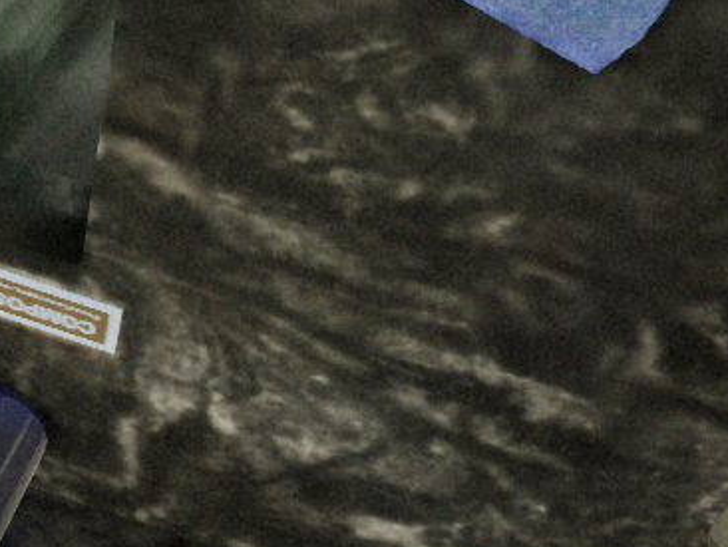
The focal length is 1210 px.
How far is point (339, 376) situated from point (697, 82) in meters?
0.220

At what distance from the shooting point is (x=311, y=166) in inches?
19.99

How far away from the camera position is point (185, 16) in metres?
0.473

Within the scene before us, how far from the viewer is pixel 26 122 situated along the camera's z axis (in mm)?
782

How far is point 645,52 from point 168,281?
0.780 feet

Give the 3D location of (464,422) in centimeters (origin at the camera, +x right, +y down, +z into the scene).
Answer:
(4.9, 7.3, 59.0)

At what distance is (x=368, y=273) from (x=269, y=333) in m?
0.065

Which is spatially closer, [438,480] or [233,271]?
[233,271]

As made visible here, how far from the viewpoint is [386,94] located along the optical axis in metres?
0.480

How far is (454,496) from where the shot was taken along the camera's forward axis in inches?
24.69

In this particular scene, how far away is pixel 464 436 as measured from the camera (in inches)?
23.48

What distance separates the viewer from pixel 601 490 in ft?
1.980

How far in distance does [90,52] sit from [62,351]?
0.288m

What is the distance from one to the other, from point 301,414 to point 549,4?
0.263 meters

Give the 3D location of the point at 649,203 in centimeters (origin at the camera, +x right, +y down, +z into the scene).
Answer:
(11.2, -2.7, 49.1)

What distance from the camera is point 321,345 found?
57.4cm

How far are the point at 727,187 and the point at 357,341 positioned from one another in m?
0.178

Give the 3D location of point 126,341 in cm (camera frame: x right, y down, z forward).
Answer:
(-11.8, 3.4, 59.6)

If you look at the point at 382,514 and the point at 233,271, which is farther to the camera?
the point at 382,514

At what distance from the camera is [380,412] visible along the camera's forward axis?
1.957 ft
